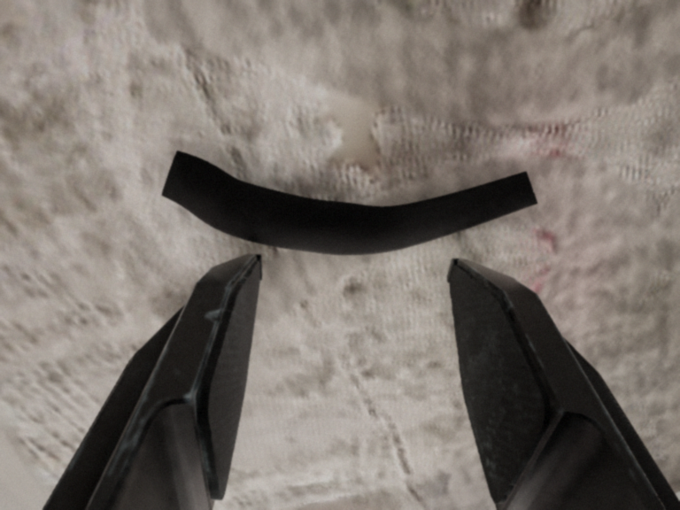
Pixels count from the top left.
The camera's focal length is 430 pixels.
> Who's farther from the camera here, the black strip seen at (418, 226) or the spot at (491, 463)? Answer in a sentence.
Of the black strip seen at (418, 226) and the spot at (491, 463), the one with the larger depth is the black strip seen at (418, 226).
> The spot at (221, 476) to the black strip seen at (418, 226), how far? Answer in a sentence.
The segment joining the spot at (221, 476) and the black strip seen at (418, 226) has a length of 6.3 centimetres.
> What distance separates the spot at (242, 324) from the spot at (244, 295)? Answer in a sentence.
distance from the spot at (242, 324) to the spot at (244, 295) is roughly 0.5 centimetres
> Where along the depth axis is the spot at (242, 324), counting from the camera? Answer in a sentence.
In this image, the depth of the spot at (242, 324) is roughly 8.0 centimetres.
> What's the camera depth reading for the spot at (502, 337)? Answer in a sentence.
The camera depth at the spot at (502, 337) is 7.3 centimetres.
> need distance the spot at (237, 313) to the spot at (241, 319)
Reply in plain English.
Straight-line distance, the spot at (237, 313) to the spot at (241, 319): 0.5 centimetres.
